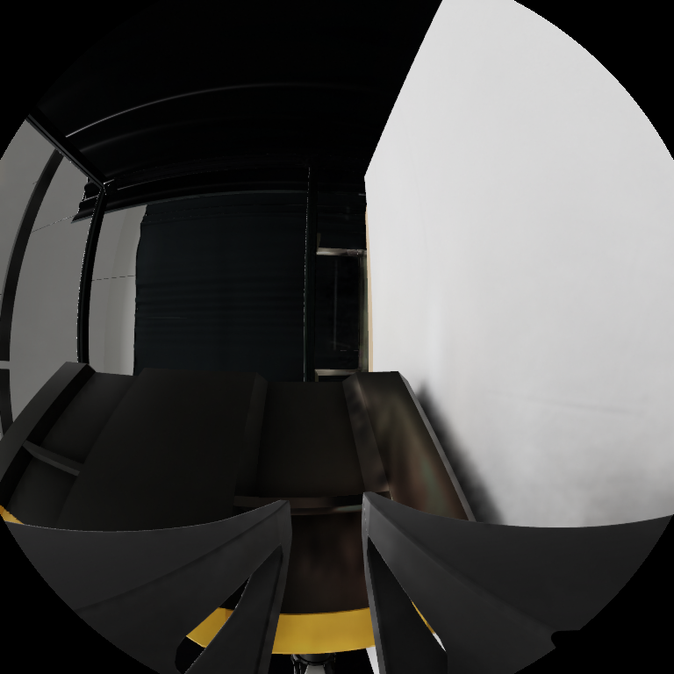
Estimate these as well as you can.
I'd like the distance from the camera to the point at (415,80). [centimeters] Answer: 14.2cm
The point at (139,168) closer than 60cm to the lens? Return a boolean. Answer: False
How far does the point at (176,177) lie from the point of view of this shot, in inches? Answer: 40.1in
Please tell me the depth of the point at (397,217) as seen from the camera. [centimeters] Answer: 22.3cm
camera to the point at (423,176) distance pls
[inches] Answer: 6.5in
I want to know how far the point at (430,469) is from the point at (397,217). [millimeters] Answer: 209mm
